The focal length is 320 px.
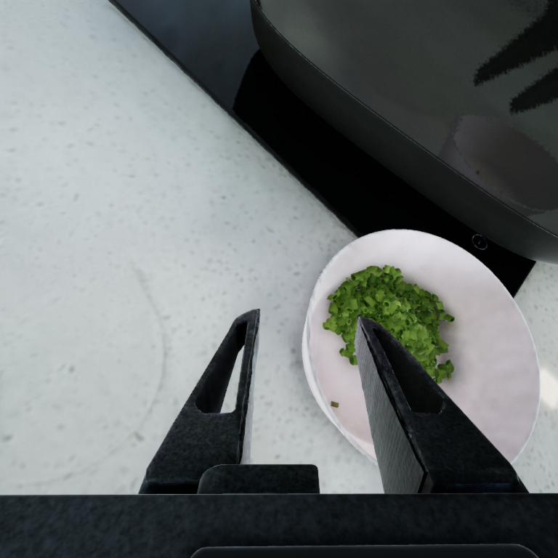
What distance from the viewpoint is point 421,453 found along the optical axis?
0.06 metres

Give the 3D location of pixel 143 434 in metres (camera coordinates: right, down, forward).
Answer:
(-0.065, 0.074, 0.153)

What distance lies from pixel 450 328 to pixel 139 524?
7.86 inches

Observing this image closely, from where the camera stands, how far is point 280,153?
0.23m

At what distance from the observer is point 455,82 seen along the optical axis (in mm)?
144

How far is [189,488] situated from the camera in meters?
0.06

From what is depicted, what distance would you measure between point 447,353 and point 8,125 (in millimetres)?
303

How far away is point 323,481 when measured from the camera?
16.2 centimetres

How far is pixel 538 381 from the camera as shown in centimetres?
15.3

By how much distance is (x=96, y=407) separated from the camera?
15.3 cm

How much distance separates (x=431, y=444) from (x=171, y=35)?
0.31 metres

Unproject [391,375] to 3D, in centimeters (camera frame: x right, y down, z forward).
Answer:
(3.0, 2.6, 8.5)

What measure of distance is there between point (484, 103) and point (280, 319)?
14.3cm

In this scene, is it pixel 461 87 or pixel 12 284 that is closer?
pixel 461 87

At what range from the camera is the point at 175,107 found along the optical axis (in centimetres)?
22.8

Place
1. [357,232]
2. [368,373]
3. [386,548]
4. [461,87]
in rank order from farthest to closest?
[357,232], [461,87], [368,373], [386,548]

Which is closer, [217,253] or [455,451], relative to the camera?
[455,451]
